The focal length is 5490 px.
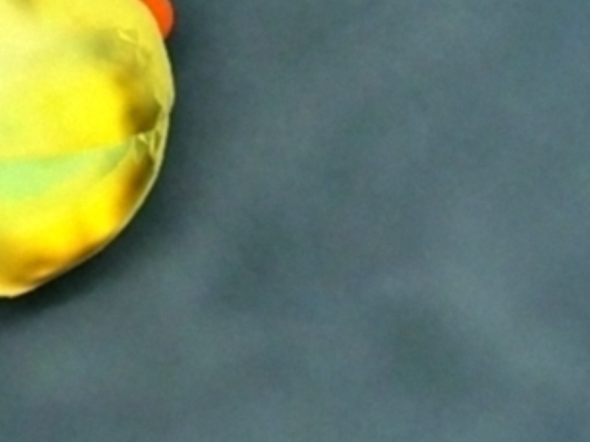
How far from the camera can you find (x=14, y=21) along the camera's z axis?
21.78 inches

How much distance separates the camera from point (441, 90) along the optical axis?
0.583m

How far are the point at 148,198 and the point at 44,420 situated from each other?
0.089 feet

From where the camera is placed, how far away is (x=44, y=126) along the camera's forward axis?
0.555 meters

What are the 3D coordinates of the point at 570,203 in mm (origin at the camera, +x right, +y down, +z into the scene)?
(29, -2, 576)

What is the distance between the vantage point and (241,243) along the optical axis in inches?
22.72

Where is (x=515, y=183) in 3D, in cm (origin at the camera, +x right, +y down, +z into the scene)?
(2.3, -0.4, 57.8)

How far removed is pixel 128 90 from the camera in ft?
1.832

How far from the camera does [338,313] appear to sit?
57.3 centimetres

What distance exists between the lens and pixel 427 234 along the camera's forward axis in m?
0.576

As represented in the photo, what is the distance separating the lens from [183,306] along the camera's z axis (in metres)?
0.575

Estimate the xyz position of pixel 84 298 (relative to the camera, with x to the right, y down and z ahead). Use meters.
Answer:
(-0.022, 0.008, 0.576)

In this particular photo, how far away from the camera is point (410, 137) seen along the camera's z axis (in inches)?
22.86
